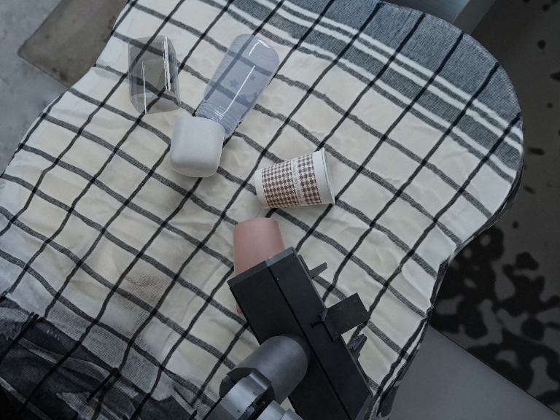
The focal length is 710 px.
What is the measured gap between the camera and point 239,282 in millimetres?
610

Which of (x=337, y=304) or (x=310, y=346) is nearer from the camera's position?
(x=310, y=346)

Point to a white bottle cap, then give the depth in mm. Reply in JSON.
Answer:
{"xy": [189, 154], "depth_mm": 885}

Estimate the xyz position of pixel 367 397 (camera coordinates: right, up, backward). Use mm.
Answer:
(80, -172, -646)

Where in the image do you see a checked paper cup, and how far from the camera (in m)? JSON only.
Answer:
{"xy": [300, 173], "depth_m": 0.866}

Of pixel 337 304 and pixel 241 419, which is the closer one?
pixel 241 419

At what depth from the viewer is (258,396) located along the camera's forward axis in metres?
0.468

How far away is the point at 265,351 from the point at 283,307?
6.6 centimetres

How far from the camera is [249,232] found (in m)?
0.852

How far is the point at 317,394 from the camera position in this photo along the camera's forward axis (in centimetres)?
59.8

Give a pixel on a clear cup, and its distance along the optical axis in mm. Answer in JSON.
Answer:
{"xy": [154, 96], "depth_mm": 980}

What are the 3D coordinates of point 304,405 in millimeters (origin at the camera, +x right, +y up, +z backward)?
(21, -167, -603)

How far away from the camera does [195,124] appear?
2.925 ft

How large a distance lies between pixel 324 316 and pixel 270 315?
0.164ft

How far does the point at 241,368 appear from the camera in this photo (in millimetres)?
506

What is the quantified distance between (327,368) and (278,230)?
29.4cm

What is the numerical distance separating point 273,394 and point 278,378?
0.051ft

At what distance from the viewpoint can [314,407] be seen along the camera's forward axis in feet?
1.969

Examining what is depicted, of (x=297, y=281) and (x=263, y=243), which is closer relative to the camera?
(x=297, y=281)

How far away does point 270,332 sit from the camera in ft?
1.986

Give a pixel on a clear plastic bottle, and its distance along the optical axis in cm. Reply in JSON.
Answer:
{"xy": [247, 74], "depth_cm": 90.7}
